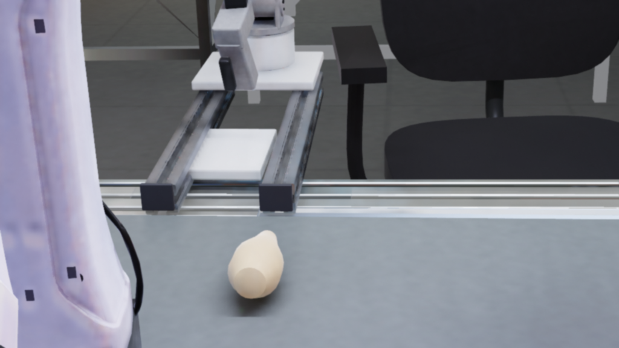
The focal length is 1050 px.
What's the camera's distance to the surface at (514,327)?
A: 0.260 m
B: 0.441 m
C: 0.750 m
D: 1.276 m
C
Please tell me the depth of the surface at (212,238) as seen from the camera.
A: 3.272 m
B: 1.712 m
C: 0.896 m
C
For this image, determine the depth of the surface at (535,143).
A: 1.878 m
B: 3.680 m
A
Is the distance from the camera to the surface at (338,339) greater than the distance to the surface at (544,148)?
A: Yes
B: No
B
Need depth of the surface at (359,327) from the camera.
A: 1.963 m
B: 0.757 m
C: 1.219 m
D: 0.470 m
B
